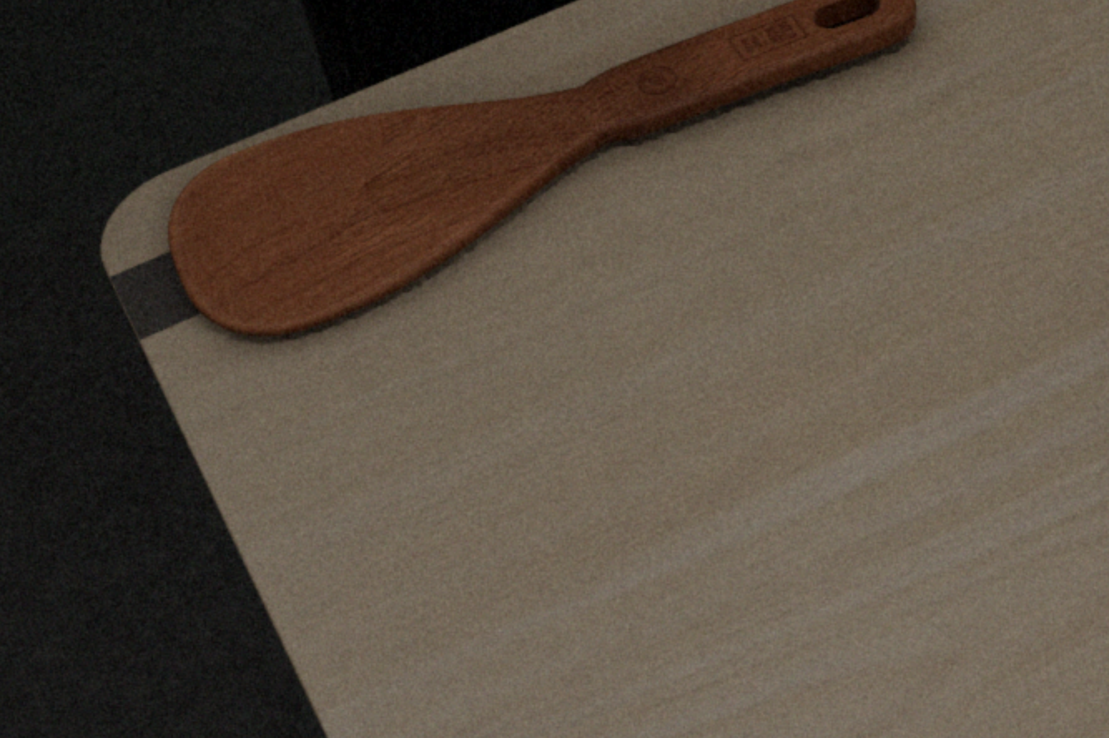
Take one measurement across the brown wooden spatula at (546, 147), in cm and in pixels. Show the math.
True span: about 21.5 cm
Edge pixels: (176, 271), (915, 25)
Span in the image = sqrt((915 - 176)^2 + (271 - 25)^2) = 779 px
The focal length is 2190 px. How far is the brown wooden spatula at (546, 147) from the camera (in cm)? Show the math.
Distance = focal length * true span / span in the image = 2190 * 21.5 / 779 = 60.4 cm
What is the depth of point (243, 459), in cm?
55.0
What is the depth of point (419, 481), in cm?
53.9
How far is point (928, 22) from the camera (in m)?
0.628
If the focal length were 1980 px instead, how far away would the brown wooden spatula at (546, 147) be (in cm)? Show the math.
Distance = focal length * true span / span in the image = 1980 * 21.5 / 779 = 54.6 cm
